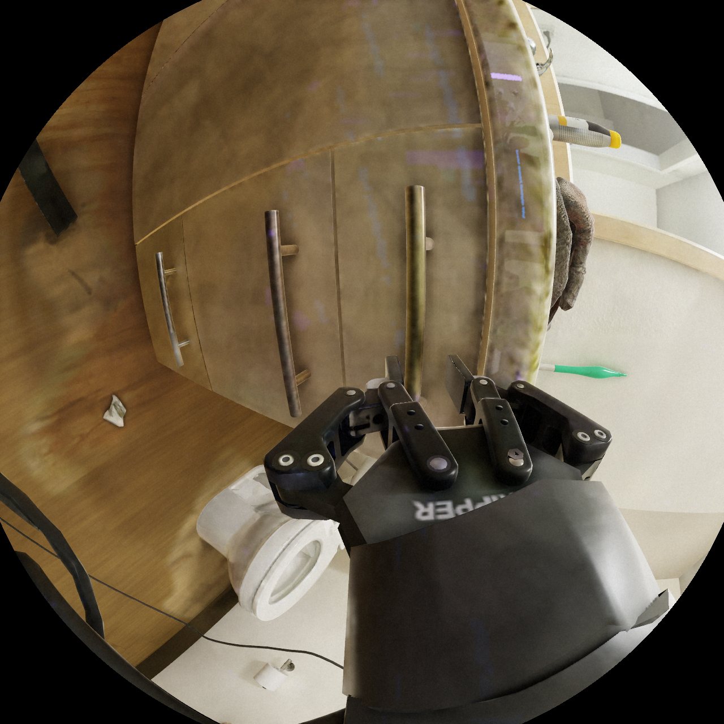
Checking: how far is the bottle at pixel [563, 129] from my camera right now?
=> 9.1 inches
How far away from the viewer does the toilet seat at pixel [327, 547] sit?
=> 33.0 inches
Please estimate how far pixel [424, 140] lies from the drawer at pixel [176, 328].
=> 19.2 inches
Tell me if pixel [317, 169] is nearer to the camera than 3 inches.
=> No
